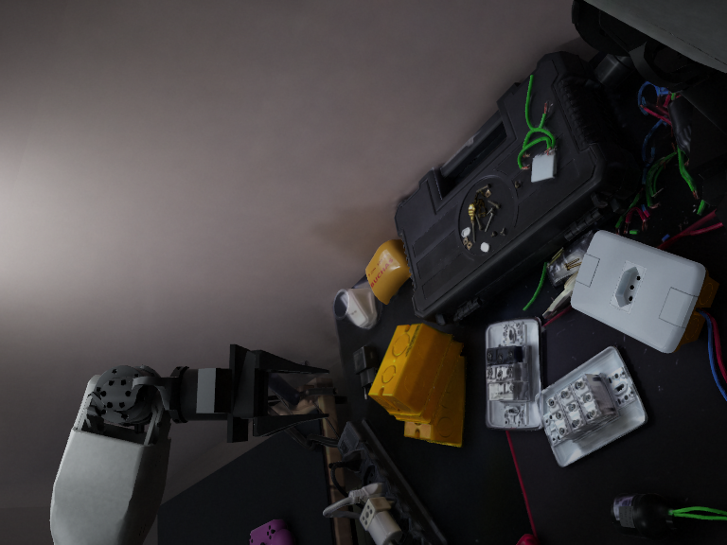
How far away from the viewer does the white adapter at [383, 521] sit? Answer: 0.852 m
Quick one: depth of the white wall socket at [636, 274]? Answer: 0.616 m
Okay, how far behind the rectangular cover at [584, 270] does the yellow wall box at [398, 395] sit? Answer: 0.154 m
At what distance from the camera does the black tool case at [426, 239] appear? Answer: 0.862 m
Tell me the distance from the viewpoint to pixel [119, 67]. Answer: 0.671 m
